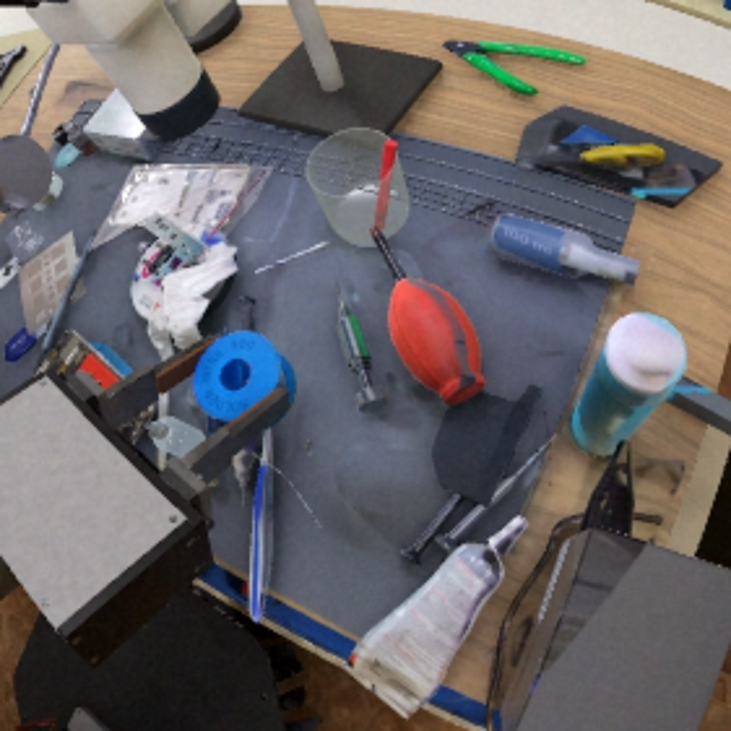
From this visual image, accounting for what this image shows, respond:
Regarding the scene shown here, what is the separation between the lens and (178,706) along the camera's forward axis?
2.461ft

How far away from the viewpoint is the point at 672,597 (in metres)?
0.228

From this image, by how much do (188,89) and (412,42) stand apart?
0.314m

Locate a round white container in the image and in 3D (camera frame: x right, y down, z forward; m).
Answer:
(152, 295), at (-0.195, -0.068, 0.494)

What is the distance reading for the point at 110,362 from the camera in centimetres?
49.2

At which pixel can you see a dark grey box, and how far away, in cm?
[646,615], 22.9 cm

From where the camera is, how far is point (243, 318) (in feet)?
1.520

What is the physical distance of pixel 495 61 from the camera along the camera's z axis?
20.89 inches

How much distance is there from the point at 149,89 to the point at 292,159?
20.2 cm

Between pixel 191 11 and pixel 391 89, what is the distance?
9.31 inches

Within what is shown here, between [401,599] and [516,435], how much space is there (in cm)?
14.0

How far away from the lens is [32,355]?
53.5cm

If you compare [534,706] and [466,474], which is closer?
[534,706]

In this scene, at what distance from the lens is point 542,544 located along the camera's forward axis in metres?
0.362

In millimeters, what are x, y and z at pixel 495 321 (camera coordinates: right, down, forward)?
(99, -35, 426)

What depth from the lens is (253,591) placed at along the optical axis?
0.382m

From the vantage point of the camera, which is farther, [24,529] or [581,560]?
[581,560]

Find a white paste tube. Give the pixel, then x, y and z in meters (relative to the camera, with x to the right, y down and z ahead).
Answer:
[448, 607], at (0.053, 0.153, 0.334)

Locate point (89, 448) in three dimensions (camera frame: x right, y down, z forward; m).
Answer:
(-0.136, 0.038, 0.254)

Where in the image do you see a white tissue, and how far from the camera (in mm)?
[180,326], 446 mm

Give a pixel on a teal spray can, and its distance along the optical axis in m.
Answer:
[602, 417], 0.299 m

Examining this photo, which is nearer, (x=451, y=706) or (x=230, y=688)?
(x=451, y=706)

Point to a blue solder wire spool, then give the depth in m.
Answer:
[240,360], 0.333 m
